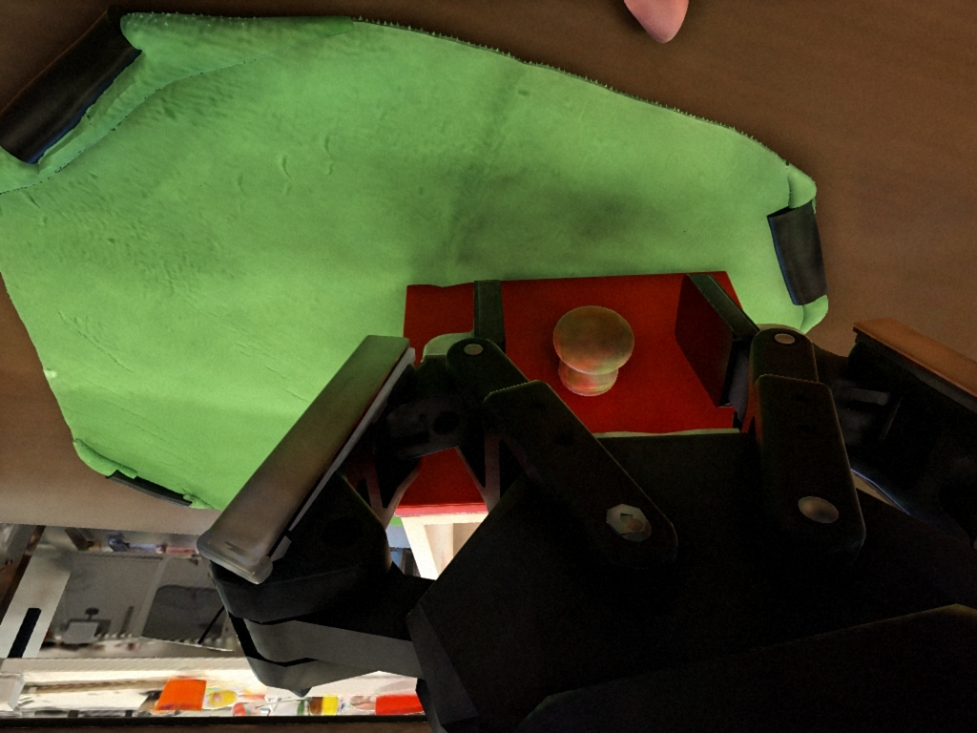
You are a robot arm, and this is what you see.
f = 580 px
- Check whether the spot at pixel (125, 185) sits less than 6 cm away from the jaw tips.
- no
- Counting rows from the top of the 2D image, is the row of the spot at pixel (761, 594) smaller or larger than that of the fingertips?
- larger
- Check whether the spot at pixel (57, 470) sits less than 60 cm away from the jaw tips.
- yes
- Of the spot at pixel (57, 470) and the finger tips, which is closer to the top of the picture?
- the finger tips
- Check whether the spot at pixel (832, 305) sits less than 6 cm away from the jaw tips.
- no
